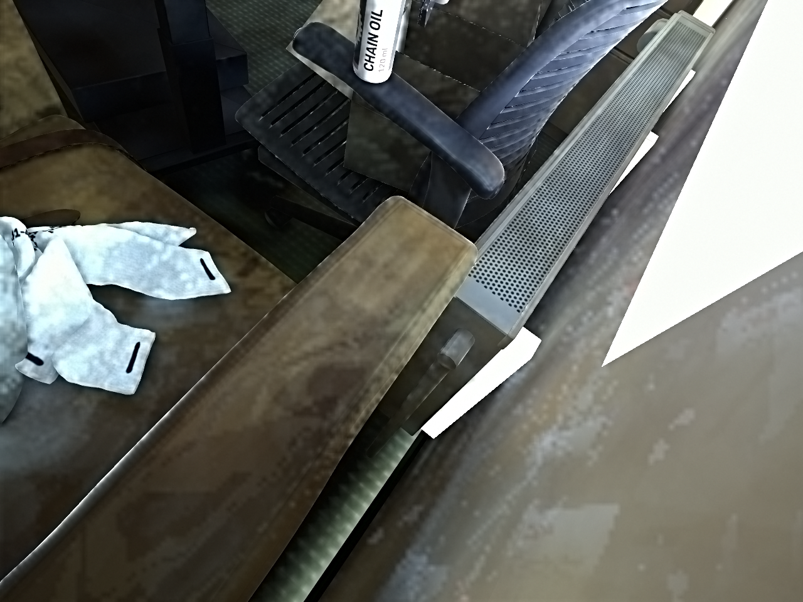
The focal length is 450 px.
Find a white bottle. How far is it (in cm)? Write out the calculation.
Position in the image: (376, 50)
Edge pixels: (355, 37), (397, 42)
Apparent size = √((397 − 355)² + (42 − 37)²) = 42 px
Real size ≈ 3.8 cm
Distance = focal length × real size ÷ apparent size = 450 × 3.8 ÷ 42 = 40.7 cm
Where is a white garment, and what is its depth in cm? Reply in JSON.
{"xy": [76, 350], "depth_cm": 47.9}
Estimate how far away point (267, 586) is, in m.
0.81
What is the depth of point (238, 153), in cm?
131.2
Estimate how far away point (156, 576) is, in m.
0.24
